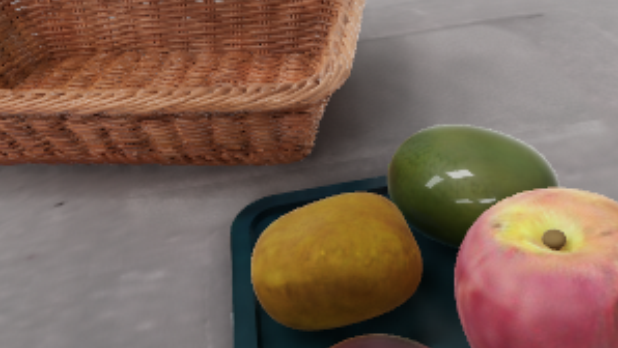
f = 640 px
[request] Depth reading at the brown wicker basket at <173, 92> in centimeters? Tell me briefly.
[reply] Roughly 34.3 cm.
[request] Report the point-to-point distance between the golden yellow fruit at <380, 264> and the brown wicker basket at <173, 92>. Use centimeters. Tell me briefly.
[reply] Roughly 16.0 cm.
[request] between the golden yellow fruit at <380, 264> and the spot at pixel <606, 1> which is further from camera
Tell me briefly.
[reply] The spot at pixel <606, 1>, I'd say.
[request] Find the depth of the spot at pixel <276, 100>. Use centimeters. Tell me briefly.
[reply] Around 32.4 cm.
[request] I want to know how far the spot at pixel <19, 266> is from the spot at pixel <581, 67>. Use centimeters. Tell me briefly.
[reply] Estimated: 37.0 cm.
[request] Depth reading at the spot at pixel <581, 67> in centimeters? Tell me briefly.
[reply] Estimated at 43.3 cm.
